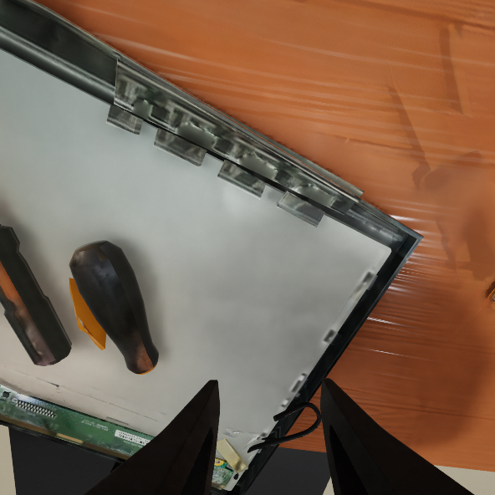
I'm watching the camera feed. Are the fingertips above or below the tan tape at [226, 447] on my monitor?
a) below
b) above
b
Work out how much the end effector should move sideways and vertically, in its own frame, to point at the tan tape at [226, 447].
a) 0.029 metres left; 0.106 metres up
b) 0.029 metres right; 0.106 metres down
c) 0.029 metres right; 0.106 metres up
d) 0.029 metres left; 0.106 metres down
d
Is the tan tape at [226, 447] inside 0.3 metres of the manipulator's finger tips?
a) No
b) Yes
b
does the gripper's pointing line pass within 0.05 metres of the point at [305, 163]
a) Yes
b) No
b
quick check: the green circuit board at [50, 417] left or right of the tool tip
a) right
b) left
b
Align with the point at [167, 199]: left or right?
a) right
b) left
b
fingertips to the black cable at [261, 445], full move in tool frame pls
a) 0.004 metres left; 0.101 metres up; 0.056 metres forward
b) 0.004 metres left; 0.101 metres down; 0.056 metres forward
b
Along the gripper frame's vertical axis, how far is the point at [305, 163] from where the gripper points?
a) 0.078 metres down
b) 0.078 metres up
b
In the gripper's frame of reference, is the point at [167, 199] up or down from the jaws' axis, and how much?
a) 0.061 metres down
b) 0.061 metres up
b
